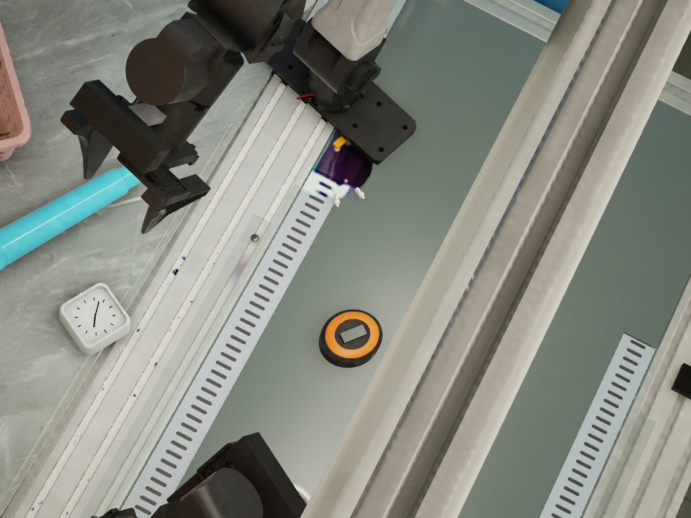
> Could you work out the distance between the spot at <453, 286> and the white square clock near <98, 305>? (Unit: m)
1.04 metres
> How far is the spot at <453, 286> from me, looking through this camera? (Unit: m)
0.89 metres
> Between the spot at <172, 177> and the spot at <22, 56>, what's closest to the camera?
The spot at <172, 177>
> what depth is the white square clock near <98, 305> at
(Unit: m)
1.88 metres
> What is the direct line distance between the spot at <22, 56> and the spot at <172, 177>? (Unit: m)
0.44 metres
